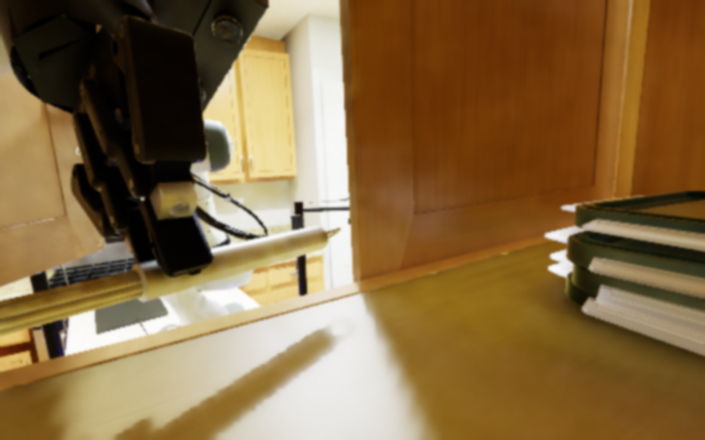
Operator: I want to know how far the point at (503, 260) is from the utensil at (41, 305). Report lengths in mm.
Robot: 320 millimeters
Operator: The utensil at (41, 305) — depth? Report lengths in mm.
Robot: 123 millimeters
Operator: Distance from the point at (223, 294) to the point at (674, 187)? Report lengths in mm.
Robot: 1661 millimeters
